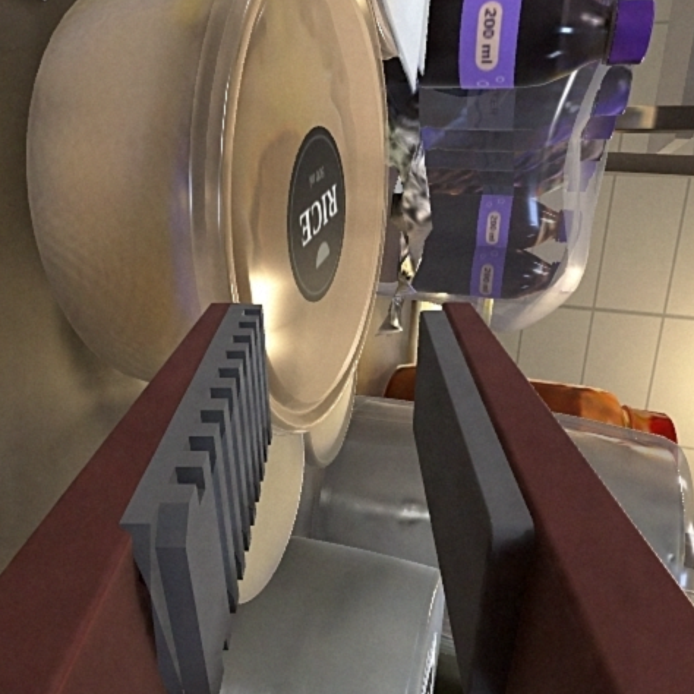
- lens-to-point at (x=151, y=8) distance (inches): 5
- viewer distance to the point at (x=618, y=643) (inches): 1
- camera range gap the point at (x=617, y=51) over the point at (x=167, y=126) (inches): 6
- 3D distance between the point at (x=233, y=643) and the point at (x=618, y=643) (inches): 11
